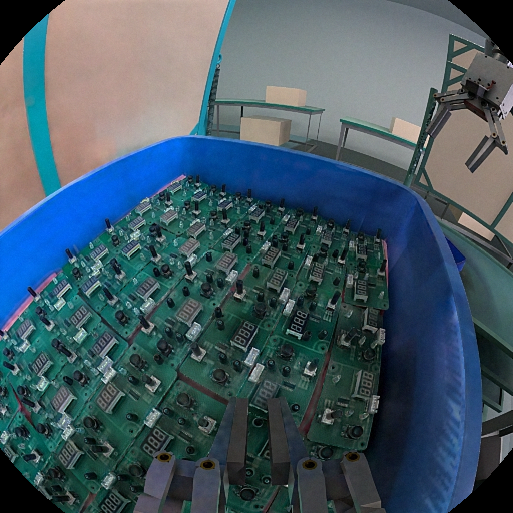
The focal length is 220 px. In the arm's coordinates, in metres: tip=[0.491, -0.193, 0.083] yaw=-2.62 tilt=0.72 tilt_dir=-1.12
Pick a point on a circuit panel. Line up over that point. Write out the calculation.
Circuit panel: pixel (134, 370)
Going straight down, the gripper lands at: (256, 413)
Gap right in the image ~ -0.100 m
Gap up in the image ~ 0.023 m
Image right, in the arm's axes = (cos(yaw), sin(yaw)) = (cos(-2.62), sin(-2.62)) = (-0.867, -0.498)
Image up, in the arm's axes = (-sin(yaw), cos(yaw)) = (0.498, -0.867)
Move = gap right * image right + gap up * image up = -0.100 * (-0.867, -0.498) + 0.023 * (0.498, -0.867) = (0.098, 0.030) m
New position = tip + move = (0.491, -0.193) + (0.098, 0.030) = (0.589, -0.163) m
Length of the move = sqrt(0.098**2 + 0.030**2) = 0.102 m
Lined up to begin with (within 0.02 m)? 0.102 >= 0.02, so no
